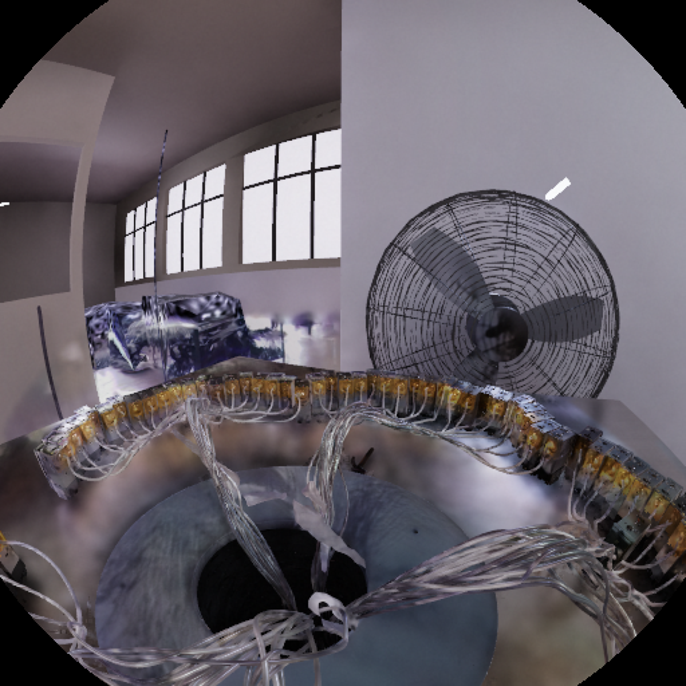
(1) How far away from the viewer does the metal box module at pixel (75, 433) sit?
A. 13.7 centimetres
B. 22.4 centimetres
Solution: B
(2) I need to know if pixel (524, 436) is closer than 20 centimetres to the camera.
A. No
B. Yes
Solution: A
(3) which is deeper pixel (472, 511) or pixel (383, 31)
A. pixel (383, 31)
B. pixel (472, 511)
Solution: A
(4) If you measured straight from pixel (211, 448) to the metal box module at pixel (75, 433) with a ruler, what would you get?
A. 82.8 centimetres
B. 42.6 centimetres
C. 160.7 centimetres
D. 22.0 centimetres
Solution: D
(5) depth of pixel (377, 476)
A. 136.8 centimetres
B. 64.3 centimetres
C. 291.3 centimetres
D. 30.2 centimetres
Solution: D
